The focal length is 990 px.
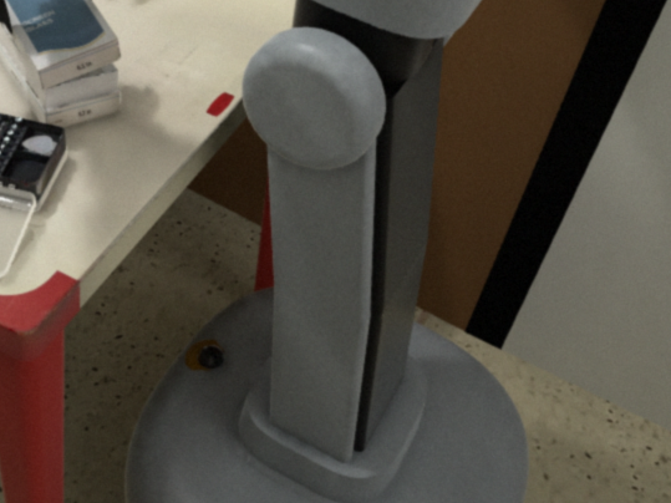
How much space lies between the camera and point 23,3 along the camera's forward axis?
1.026 meters

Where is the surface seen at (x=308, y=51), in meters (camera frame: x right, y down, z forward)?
(-0.025, -0.183, 0.898)

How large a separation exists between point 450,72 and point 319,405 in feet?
2.094

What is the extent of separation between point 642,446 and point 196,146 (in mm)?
1164

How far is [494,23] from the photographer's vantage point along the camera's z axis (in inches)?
60.45

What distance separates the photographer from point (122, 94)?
1122 mm

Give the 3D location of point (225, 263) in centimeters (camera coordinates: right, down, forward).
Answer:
(-22.1, 2.4, 199.5)

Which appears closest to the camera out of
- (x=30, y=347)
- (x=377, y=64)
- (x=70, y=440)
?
(x=30, y=347)

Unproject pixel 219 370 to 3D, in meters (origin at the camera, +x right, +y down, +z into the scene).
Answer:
(-0.174, 0.178, 1.490)

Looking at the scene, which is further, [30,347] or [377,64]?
[377,64]

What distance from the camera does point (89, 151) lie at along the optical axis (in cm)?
104.8

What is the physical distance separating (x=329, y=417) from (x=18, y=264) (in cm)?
50.1

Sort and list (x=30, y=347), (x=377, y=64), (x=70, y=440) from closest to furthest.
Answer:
(x=30, y=347) → (x=377, y=64) → (x=70, y=440)

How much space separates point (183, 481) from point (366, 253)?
1.605ft

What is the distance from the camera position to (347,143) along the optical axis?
3.072ft

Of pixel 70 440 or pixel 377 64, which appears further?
pixel 70 440

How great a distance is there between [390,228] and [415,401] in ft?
1.361

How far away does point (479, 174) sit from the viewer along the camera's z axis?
173.0cm

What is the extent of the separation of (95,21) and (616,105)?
33.49 inches

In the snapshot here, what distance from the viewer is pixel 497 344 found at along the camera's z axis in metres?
1.965

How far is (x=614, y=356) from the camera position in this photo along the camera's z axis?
6.084ft

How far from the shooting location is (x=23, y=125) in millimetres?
1010
